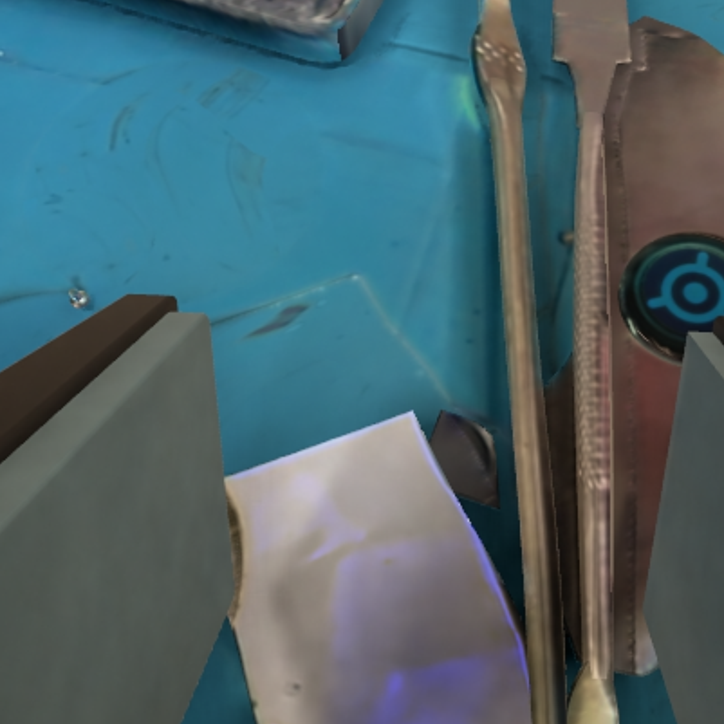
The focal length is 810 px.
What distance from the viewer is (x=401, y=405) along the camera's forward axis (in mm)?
103

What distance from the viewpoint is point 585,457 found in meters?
0.090

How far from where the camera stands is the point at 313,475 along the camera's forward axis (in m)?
0.098

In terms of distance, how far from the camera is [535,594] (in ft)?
0.276

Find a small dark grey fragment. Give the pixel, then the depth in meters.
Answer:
[477,482], 0.095 meters

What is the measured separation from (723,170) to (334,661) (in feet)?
0.270

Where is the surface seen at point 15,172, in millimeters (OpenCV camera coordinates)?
(-49, -27, 123)

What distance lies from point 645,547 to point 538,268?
40 millimetres

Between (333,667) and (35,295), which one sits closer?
(333,667)

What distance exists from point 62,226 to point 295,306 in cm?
3.5

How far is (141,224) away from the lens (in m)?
0.117

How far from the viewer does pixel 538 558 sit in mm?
86

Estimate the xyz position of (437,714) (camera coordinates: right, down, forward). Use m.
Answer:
(0.008, 0.036, 0.081)

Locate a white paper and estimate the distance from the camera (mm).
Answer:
(367,708), 83 mm

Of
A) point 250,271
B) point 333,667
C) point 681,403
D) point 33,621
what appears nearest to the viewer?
point 33,621

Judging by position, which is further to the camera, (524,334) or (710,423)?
(524,334)

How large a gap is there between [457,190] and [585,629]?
2.47 inches

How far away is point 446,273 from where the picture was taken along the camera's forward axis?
0.110m

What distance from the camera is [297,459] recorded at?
0.099 meters
